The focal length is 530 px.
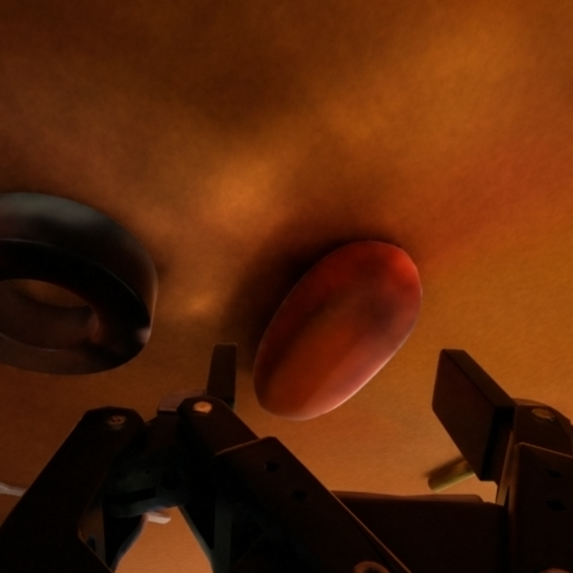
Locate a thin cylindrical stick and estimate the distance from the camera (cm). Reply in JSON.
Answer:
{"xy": [450, 479], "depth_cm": 28.5}

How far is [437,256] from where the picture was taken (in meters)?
0.17

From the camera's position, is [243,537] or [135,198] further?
[135,198]

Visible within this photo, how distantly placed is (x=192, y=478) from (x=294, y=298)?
0.07 m

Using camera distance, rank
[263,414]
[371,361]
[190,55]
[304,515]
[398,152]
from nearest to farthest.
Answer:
[304,515] → [190,55] → [398,152] → [371,361] → [263,414]

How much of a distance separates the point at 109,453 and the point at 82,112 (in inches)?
3.13

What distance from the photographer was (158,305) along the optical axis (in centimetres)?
18.1

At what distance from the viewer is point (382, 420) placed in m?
0.25

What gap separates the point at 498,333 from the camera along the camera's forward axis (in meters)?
0.20

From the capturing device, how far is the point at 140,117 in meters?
0.13

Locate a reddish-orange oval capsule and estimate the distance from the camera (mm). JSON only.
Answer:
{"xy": [320, 348], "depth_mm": 165}

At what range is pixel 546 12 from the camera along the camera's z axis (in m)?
0.11

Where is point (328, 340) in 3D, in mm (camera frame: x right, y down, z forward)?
(13, 16, 162)

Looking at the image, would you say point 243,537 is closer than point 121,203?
Yes

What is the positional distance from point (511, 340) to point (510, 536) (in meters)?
0.13

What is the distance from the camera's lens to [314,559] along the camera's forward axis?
0.244 ft

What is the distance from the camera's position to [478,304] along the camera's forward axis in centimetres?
18.5

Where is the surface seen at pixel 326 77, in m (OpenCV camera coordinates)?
(0.009, -0.047, 0.122)

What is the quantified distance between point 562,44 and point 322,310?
0.08m
